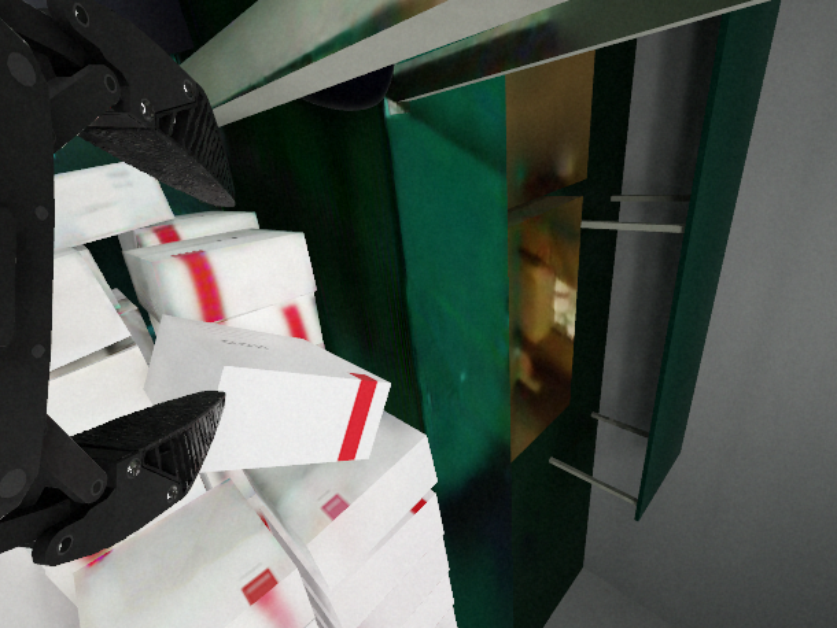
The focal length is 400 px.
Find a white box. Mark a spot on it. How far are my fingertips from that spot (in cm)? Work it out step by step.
Where the fingertips would meet: pixel (234, 300), depth ≈ 19.9 cm
White box: pixel (188, 265), depth ≈ 31.6 cm
Ahead = object depth − fingertip depth = 31.6 − 19.9 = 11.7 cm
Right of the fingertips ≈ -8.0 cm
Down from the fingertips ≈ -3.7 cm
Total distance = √(ahead² + right² + down²) = √(11.7² + (-8.0)² + (-3.7)²) = 14.6 cm
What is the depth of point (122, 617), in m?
0.276
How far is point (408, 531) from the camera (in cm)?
37.3
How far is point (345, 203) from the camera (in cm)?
71.5
